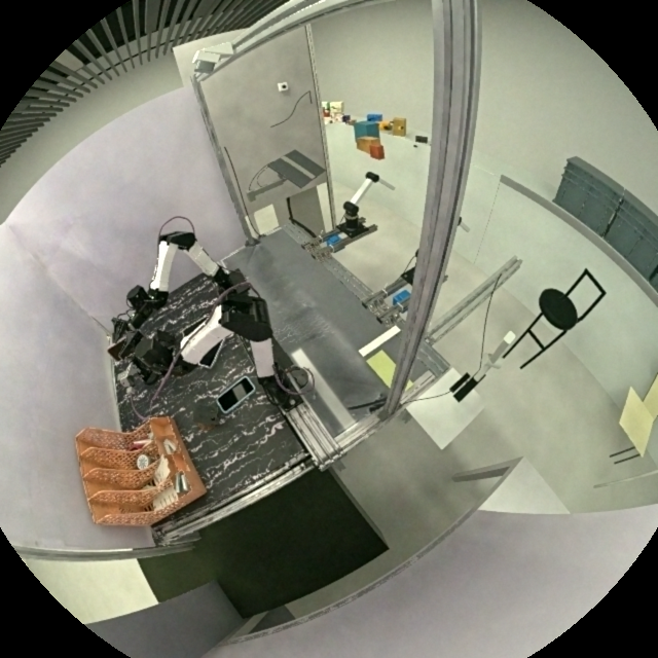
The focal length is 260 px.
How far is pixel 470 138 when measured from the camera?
0.556 feet

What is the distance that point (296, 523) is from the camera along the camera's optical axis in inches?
34.68

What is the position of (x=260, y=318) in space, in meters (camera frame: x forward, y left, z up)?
(0.588, 0.155, 0.025)

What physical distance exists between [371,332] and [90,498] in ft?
3.842

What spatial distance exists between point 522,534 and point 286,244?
151.4 centimetres

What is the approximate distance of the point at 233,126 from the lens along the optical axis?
1211 mm

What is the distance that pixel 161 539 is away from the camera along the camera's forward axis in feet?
2.088

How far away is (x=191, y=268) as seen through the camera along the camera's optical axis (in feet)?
4.282

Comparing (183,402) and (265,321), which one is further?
(183,402)

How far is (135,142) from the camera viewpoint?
2.235 ft

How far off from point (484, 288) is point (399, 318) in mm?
496

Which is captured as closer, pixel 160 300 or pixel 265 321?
pixel 265 321

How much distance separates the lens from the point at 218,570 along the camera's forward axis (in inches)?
29.54

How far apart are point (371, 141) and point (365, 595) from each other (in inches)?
86.62

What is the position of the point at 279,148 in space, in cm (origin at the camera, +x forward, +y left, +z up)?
(148.4, 33.8, 122.2)

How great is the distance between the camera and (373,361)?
0.934 meters

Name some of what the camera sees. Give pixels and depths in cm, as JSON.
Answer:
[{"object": "orange organizer tray", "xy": [93, 467], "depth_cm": 57.0}, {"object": "phone", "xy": [239, 395], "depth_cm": 90.7}]

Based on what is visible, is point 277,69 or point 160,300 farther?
point 277,69
